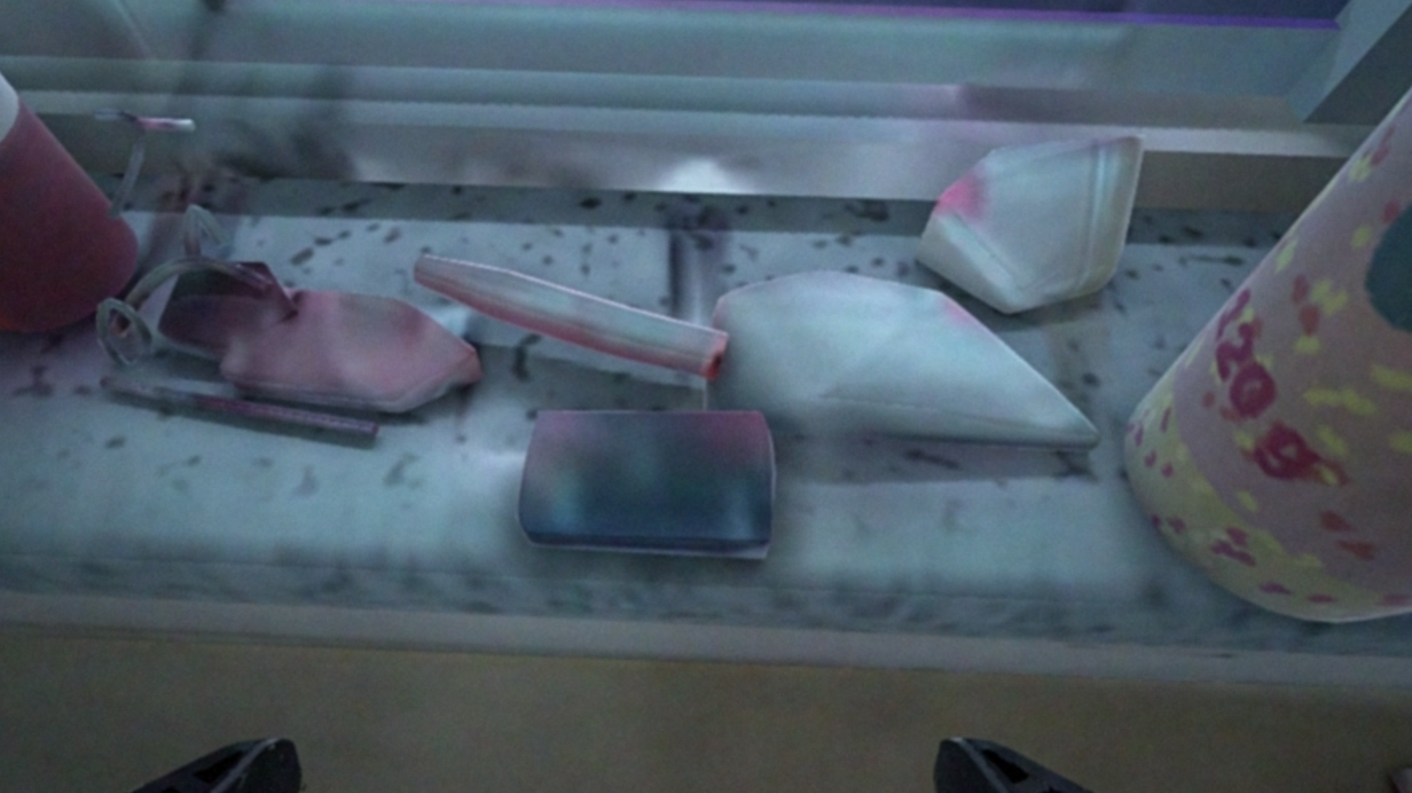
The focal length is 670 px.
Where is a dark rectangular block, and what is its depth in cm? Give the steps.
Position in the image: (620, 490)
Opposite edges: (522, 473), (774, 486)
Size in the image = √((774 − 522)² + (486 − 473)²) = 252 px
Physical size ≈ 5.7 cm
Distance from the camera = focal length × physical size ÷ size in the image = 670 × 5.7 ÷ 252 = 15.2 cm
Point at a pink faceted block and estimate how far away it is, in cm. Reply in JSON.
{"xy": [243, 333], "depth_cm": 17.4}
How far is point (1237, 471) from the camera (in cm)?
13.2
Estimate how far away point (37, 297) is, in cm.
17.6
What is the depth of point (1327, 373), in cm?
11.1
